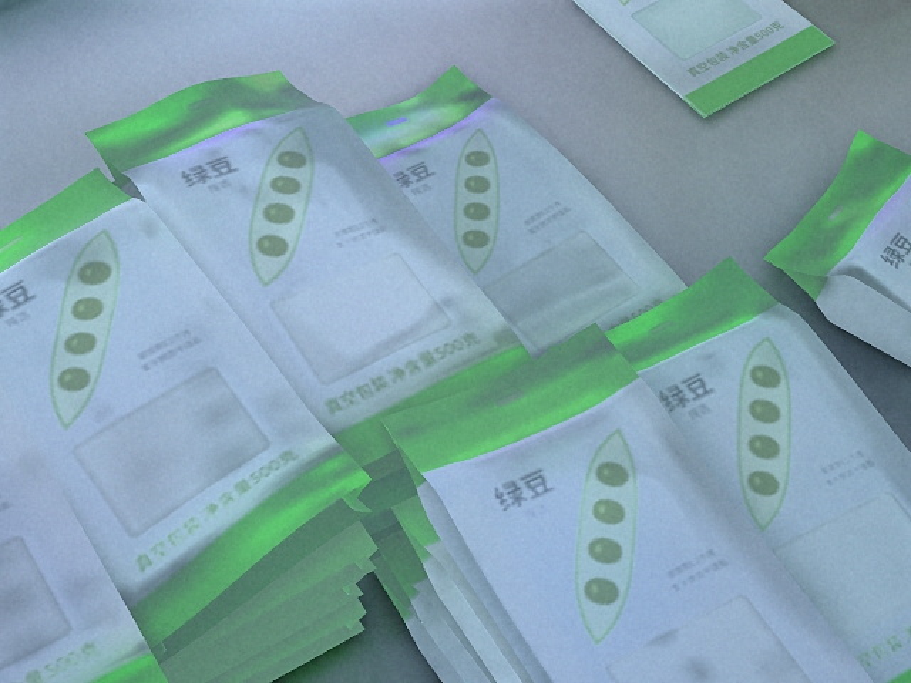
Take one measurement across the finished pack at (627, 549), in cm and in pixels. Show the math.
True span ≈ 13.4 cm
Opposite edges: (508, 641), (717, 482)
Span in the image = √((717 - 508)² + (641 - 482)²) = 263 px
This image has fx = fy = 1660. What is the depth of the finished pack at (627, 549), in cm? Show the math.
Distance from the camera = focal length × true span / span in the image = 1660 × 13.4 / 263 = 84.6 cm
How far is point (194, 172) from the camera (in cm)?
92.1
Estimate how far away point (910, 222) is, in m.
1.063
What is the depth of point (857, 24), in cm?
123.4
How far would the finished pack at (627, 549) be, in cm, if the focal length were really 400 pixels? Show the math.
Distance from the camera = focal length × true span / span in the image = 400 × 13.4 / 263 = 20.4 cm
